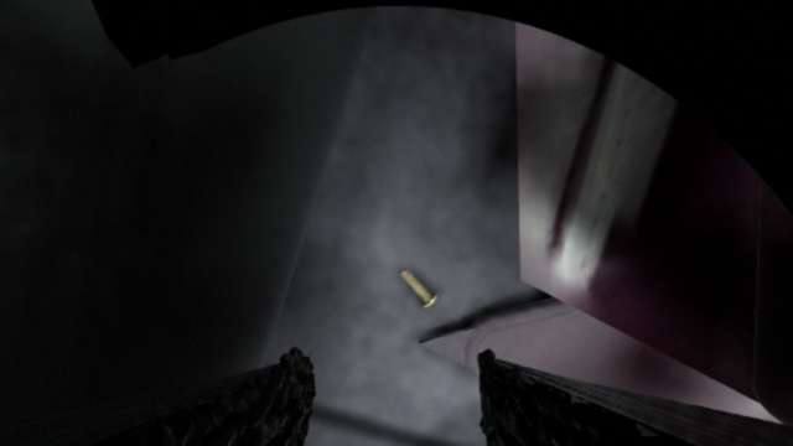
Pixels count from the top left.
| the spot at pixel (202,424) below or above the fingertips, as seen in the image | below |
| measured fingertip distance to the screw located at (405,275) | 5 in |
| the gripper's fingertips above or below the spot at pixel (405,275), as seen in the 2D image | below |
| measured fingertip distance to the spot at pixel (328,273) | 5 in |
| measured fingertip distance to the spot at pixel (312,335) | 5 in |
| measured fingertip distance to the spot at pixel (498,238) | 6 in |
